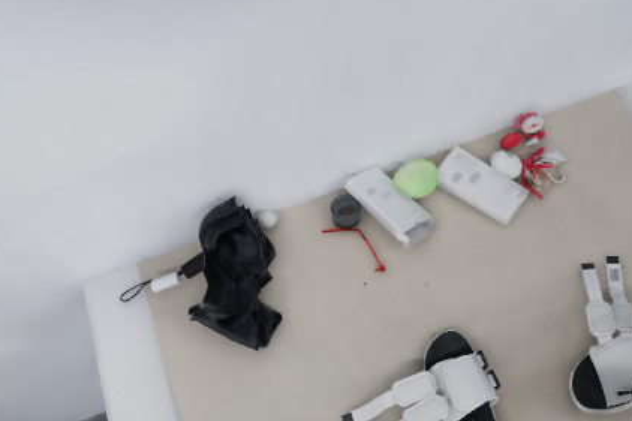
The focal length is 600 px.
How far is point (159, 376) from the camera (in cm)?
108.5
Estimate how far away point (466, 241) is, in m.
1.24
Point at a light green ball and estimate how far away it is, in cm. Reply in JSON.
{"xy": [414, 174], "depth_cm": 127.8}
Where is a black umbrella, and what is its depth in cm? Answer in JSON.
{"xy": [223, 265], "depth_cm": 109.4}
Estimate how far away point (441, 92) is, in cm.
120.5
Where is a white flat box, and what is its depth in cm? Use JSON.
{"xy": [496, 201], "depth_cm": 127.1}
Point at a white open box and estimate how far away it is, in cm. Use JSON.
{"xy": [387, 206], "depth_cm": 123.0}
